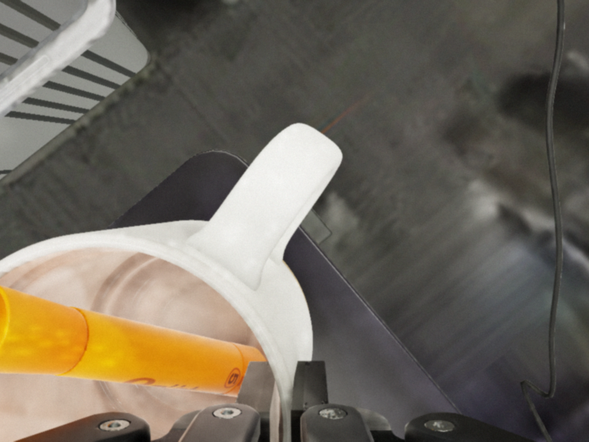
camera-to-spot at (262, 69) distance: 1024 mm
est. distance the spot at (262, 69) to the orange marker near (211, 359): 887 mm
the spot at (290, 76) distance from viewpoint: 1023 mm
